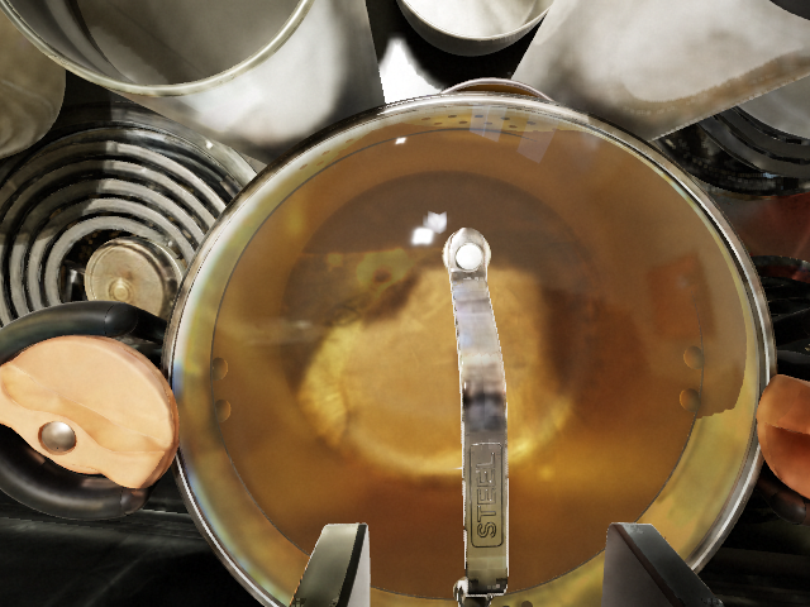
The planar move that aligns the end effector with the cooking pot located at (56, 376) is 135 mm to the left and 10 mm up.
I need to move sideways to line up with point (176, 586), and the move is 169 mm to the left.
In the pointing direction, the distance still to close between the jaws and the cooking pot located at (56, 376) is 69 mm.
